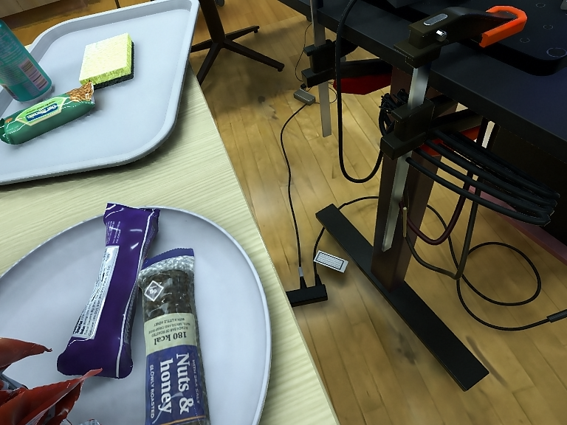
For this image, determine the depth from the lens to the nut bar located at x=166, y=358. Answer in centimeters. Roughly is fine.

22

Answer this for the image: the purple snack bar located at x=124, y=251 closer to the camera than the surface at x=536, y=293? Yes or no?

yes

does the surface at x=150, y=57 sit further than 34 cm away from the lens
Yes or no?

yes

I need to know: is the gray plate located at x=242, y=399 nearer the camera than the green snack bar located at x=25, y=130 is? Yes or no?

yes

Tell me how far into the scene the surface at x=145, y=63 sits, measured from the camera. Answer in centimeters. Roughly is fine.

51

